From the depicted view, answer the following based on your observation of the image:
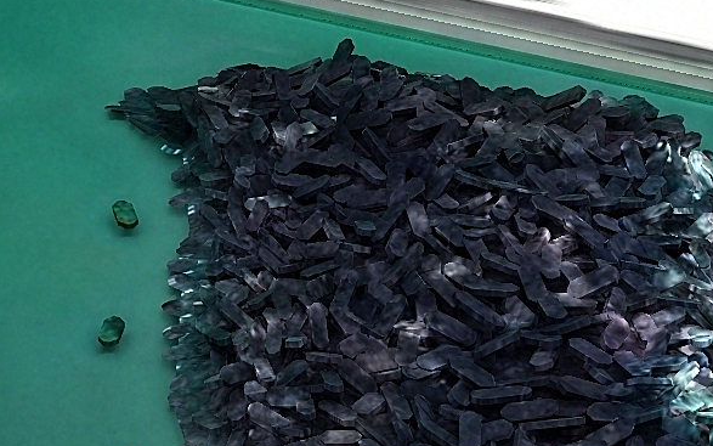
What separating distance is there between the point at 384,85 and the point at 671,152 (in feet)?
0.185

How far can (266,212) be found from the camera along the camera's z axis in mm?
415

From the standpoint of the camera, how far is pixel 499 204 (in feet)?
1.348

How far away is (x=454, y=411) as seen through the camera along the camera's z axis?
371 mm

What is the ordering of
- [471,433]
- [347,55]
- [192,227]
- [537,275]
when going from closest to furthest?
1. [471,433]
2. [537,275]
3. [192,227]
4. [347,55]

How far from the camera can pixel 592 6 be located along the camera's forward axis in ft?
1.603

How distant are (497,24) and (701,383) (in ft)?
0.401

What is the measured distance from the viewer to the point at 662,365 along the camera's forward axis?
15.12 inches

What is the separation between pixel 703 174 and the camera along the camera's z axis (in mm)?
436

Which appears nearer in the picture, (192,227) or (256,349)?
(256,349)

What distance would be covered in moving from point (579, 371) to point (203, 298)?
0.068 meters

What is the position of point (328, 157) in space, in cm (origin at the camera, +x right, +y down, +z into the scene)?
(-0.5, -1.2, 42.8)

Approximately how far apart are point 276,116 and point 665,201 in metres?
0.077

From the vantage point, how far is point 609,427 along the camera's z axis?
0.372 meters

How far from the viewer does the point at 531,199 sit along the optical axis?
0.410m

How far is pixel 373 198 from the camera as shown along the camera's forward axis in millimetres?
416

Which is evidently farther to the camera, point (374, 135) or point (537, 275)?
point (374, 135)

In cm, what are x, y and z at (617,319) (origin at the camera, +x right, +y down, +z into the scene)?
(4.4, 1.6, 39.0)

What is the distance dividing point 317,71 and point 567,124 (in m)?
0.055

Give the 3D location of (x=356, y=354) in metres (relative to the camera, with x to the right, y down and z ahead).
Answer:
(0.000, 0.022, 0.383)

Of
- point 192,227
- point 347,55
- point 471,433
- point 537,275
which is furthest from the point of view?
point 347,55

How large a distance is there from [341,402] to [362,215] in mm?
46

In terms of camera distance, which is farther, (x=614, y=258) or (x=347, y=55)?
(x=347, y=55)
